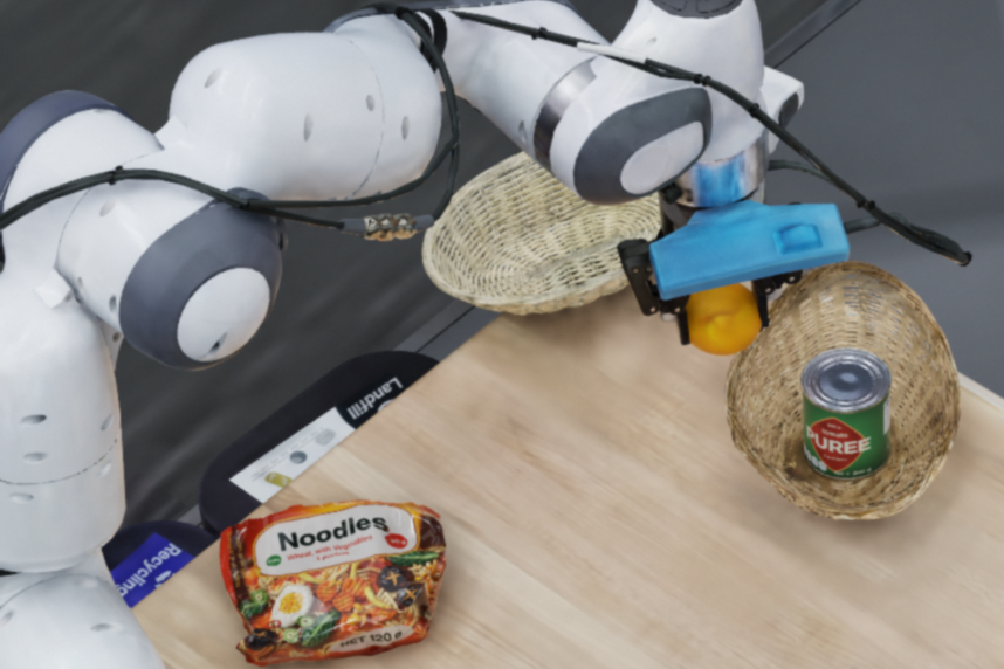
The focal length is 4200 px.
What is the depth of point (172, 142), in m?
2.602
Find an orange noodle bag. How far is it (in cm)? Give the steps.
Pixel: (351, 602)
Endpoints: (227, 591), (444, 569)
Apparent size = sqrt((444 - 227)^2 + (591 - 569)^2) = 218 px
True size ≈ 16.0 cm
Distance from the camera = focal length * true size / apparent size = 4200 * 16.0 / 218 = 308.3 cm
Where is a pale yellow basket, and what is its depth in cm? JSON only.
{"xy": [509, 271], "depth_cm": 332.3}
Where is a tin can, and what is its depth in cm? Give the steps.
Pixel: (857, 447)
Endpoints: (846, 347), (846, 481)
Apparent size = 481 - 347 = 134 px
True size ≈ 10.0 cm
Distance from the camera = focal length * true size / apparent size = 4200 * 10.0 / 134 = 313.4 cm
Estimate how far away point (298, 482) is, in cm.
319.6
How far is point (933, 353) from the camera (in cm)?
316.8
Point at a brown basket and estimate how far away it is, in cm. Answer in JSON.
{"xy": [813, 489], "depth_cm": 314.0}
